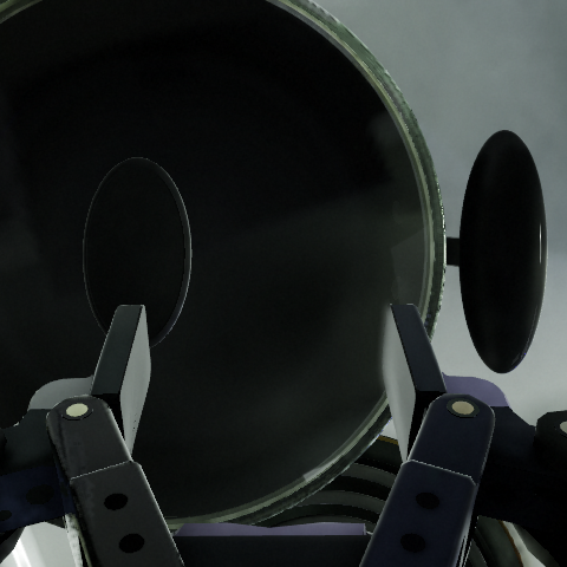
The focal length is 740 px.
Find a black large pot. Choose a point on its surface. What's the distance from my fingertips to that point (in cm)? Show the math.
Where the fingertips would meet: at (267, 327), depth ≈ 18.8 cm
Black large pot: at (512, 292), depth ≈ 29.9 cm
Forward = object depth − fingertip depth = 29.9 − 18.8 = 11.1 cm
Right of the fingertips ≈ 9.9 cm
Down from the fingertips ≈ -0.8 cm
Distance = √(forward² + right² + down²) = √(11.1² + 9.9² + (-0.8)²) = 14.9 cm
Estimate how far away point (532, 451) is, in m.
0.14
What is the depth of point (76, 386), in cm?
15.3
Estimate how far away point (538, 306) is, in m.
0.30
